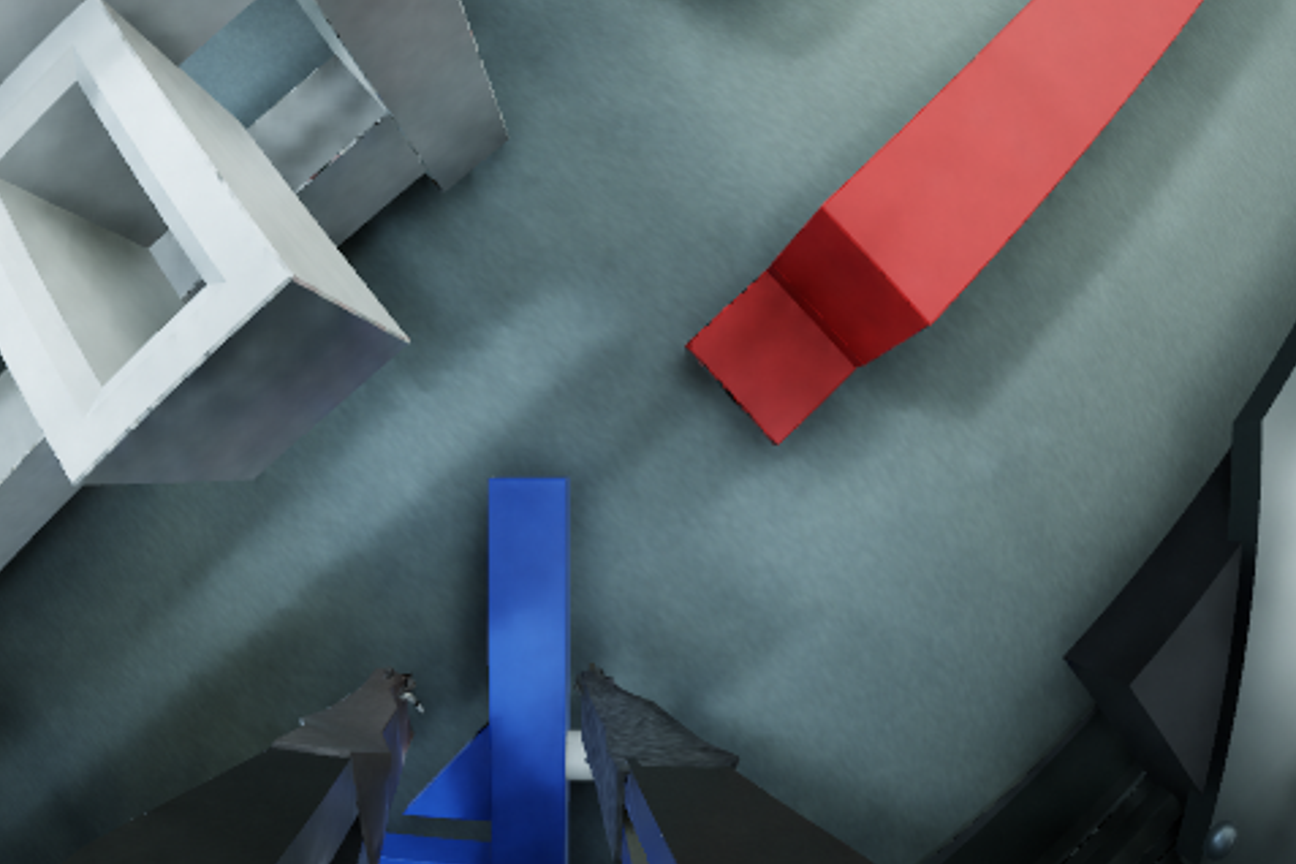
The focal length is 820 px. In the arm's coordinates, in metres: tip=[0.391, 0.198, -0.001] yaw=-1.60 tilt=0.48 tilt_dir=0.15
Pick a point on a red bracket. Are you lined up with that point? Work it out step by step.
Red bracket: at (900, 289)
Going straight down, the gripper lands at: (507, 681)
Gap right in the picture ≈ 0.065 m
Gap up in the picture ≈ 0.066 m
Picture right, in the arm's axes = (cos(yaw), sin(yaw)) = (cos(-1.60), sin(-1.60)) = (-0.029, -1.000)
Picture up, in the arm's axes = (-sin(yaw), cos(yaw)) = (1.000, -0.029)
Move = gap right * picture right + gap up * picture up = 0.065 * (-0.029, -1.000) + 0.066 * (1.000, -0.029) = (0.064, -0.067) m
Goal = tip + move = (0.391, 0.198) + (0.064, -0.067) = (0.455, 0.131) m
Length of the move = sqrt(0.064^2 + (-0.067)^2) = 0.093 m
Lined up (within 0.02 m)? 0.093 >= 0.02, so no
